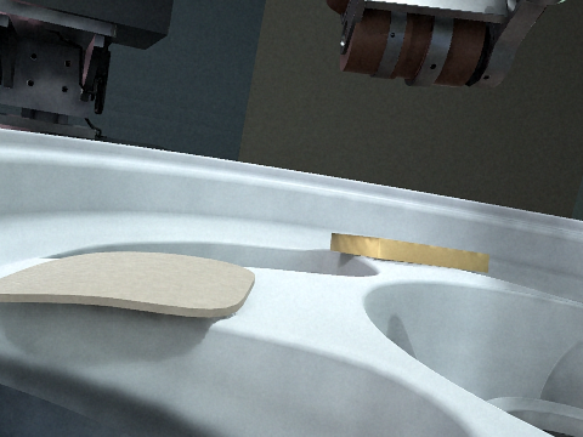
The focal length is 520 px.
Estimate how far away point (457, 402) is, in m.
0.093
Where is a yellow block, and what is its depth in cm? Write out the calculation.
Pixel: (417, 253)
Opposite edges: (330, 241), (487, 263)
Apparent span = √((487 − 330)² + (263 − 241)²) = 159 px
Actual span ≈ 7.8 cm
Depth = focal length × actual span ÷ apparent span = 520 × 7.8 ÷ 159 = 25.5 cm
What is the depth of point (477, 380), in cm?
19.8
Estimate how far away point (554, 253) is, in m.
0.331
